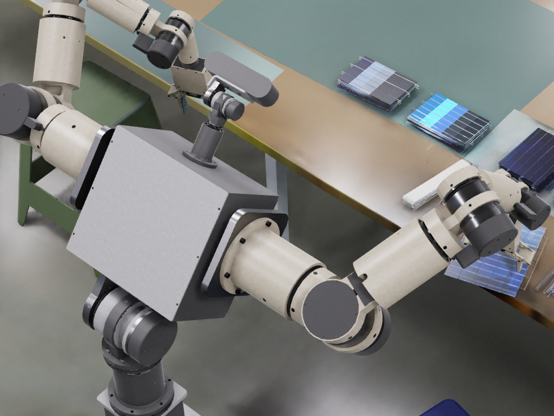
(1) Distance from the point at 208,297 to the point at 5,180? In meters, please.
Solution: 1.88m
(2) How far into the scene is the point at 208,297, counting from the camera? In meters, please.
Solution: 2.65m
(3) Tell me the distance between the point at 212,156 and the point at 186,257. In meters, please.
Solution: 0.21m
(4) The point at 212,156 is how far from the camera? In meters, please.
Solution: 2.66m
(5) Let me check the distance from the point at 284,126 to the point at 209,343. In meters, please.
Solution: 0.79m
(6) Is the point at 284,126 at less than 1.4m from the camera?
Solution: no
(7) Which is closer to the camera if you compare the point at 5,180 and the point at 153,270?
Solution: the point at 153,270
